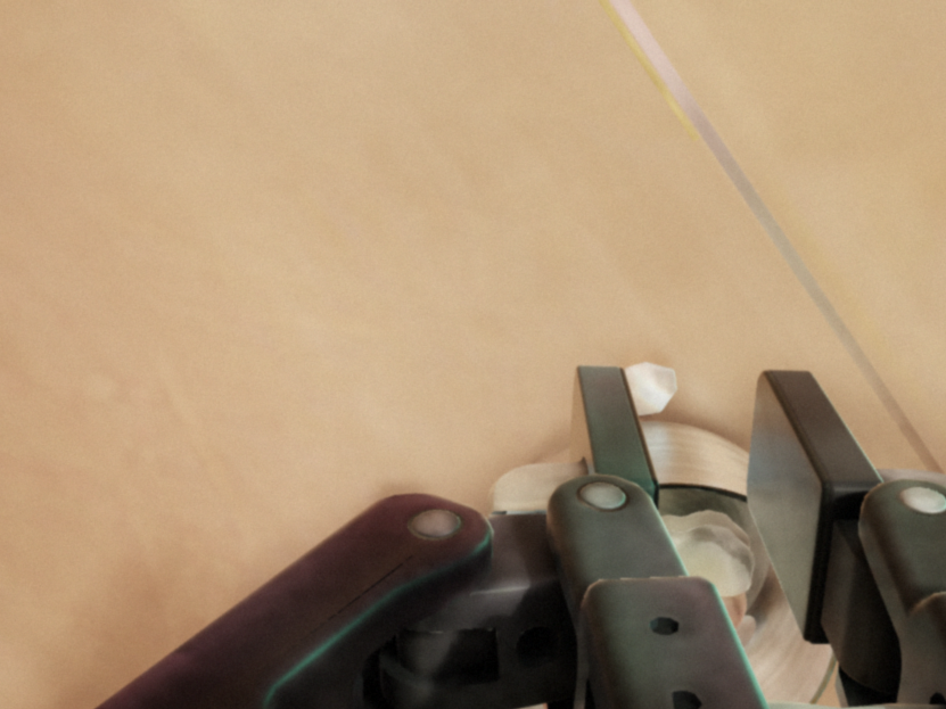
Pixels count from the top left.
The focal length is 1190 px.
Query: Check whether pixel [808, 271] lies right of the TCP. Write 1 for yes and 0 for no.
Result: 1
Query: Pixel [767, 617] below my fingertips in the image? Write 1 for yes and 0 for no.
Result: 1
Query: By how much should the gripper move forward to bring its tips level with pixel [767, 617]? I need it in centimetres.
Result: 3.9 cm
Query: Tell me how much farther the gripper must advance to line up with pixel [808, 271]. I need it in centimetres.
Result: 4.2 cm
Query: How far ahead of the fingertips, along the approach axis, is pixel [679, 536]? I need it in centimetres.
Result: 2.8 cm
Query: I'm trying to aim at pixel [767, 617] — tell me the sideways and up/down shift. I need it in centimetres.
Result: 2.7 cm right, then 6.0 cm down
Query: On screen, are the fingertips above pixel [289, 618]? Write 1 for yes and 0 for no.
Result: 1
